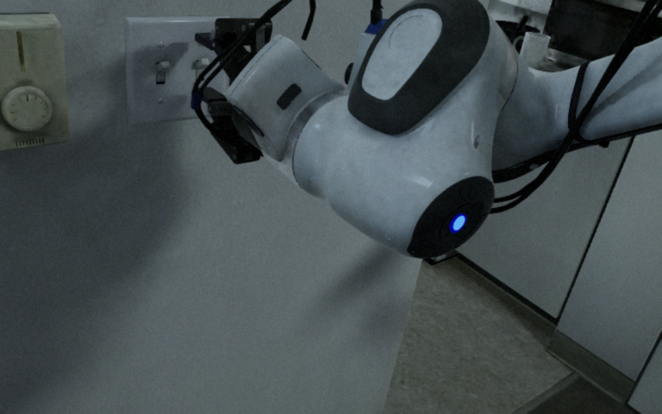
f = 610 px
(1) which one is more distant the thermostat dial seen at (24, 113) or the mug seen at (531, 51)
Solution: the mug
(2) Work out how far the spot at (409, 293) is from the camera's viewpoint. Use meters.
Solution: 1.2 meters
(3) Straight-line distance, the mug seen at (531, 51) to the thermostat dial seen at (24, 113) (meters)?
Solution: 2.0 meters
(4) For this image, determine the depth of the spot at (613, 34). Use meters.
Solution: 2.1 meters
(5) What depth does the camera see the spot at (73, 191) at (meters)?
Solution: 0.6 meters
(6) Which sits further from the lens, the spot at (614, 149) or the spot at (522, 242)?
Solution: the spot at (522, 242)
